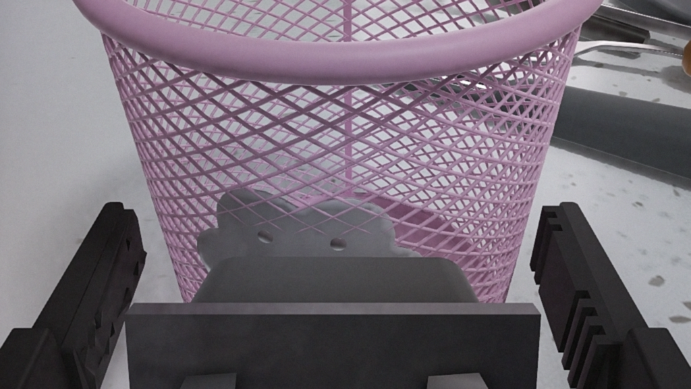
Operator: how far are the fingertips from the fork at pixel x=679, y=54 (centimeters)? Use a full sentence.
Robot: The gap between the jaw tips and the fork at pixel x=679, y=54 is about 16.9 centimeters.
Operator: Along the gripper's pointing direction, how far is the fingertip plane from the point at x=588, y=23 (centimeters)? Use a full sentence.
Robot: The along-axis distance from the fingertips to the point at x=588, y=23 works out to 14.3 centimeters.
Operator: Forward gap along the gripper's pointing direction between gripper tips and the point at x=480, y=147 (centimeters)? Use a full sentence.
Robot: The point at x=480, y=147 lies ahead of the gripper tips, along the gripper axis, by 3.0 centimeters.
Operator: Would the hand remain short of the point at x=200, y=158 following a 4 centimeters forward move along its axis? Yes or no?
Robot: no
